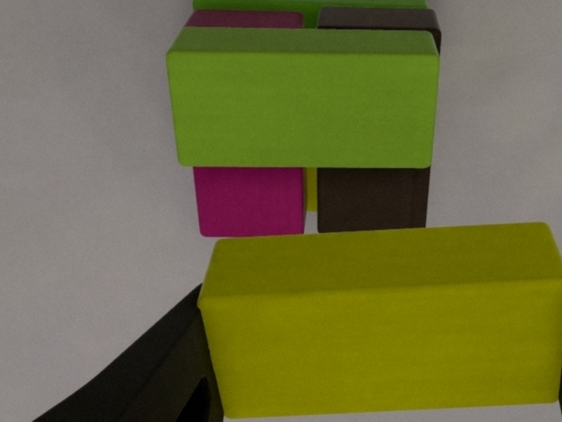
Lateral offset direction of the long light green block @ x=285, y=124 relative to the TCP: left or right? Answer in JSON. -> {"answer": "left"}
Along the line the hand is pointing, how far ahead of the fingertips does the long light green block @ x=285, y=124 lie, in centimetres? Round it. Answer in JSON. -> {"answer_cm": 4}
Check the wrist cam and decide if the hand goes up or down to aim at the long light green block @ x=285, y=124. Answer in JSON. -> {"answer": "up"}
